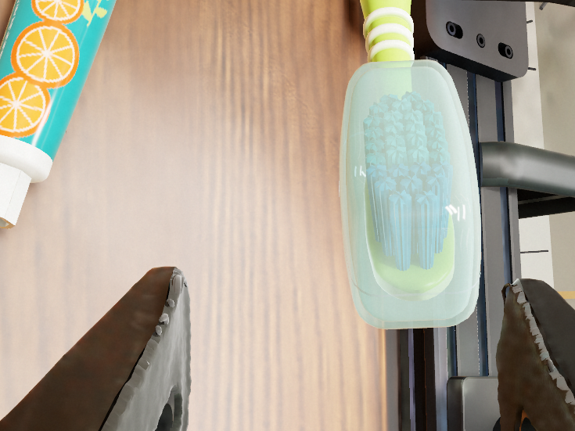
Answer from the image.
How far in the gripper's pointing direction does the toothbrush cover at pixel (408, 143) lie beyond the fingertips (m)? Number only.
0.020
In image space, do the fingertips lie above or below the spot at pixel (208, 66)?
below
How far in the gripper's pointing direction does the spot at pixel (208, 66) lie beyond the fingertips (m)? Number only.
0.185
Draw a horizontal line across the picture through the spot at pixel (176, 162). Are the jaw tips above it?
no
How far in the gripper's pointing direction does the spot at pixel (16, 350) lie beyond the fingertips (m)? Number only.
0.086
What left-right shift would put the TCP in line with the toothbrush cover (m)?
right: 0.007
